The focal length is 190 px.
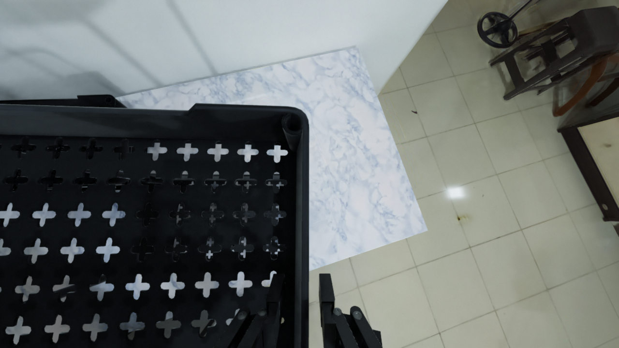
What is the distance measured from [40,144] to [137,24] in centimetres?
39.1

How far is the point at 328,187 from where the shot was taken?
21.06 inches

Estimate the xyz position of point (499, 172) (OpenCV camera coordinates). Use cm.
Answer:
(137.4, -0.9, 135.3)

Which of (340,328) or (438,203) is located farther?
(438,203)

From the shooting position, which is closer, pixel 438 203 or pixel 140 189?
pixel 140 189

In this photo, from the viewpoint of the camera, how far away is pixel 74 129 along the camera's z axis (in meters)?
0.148

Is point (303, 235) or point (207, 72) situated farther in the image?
point (207, 72)

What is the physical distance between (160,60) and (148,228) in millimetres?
531

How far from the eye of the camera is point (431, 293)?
119.0 cm

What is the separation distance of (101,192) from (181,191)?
0.332 meters

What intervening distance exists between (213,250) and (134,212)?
1.085 feet

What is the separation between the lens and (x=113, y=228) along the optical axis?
0.495 ft

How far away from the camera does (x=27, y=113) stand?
0.124m

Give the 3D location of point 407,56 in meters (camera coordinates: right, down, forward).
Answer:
(0.768, -0.916, 1.459)

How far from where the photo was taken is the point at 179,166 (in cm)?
16.2

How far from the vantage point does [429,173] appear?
1.317 meters

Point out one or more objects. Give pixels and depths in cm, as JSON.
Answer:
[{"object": "dark stool", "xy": [593, 36], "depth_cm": 103.1}]

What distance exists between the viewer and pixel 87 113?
0.403ft
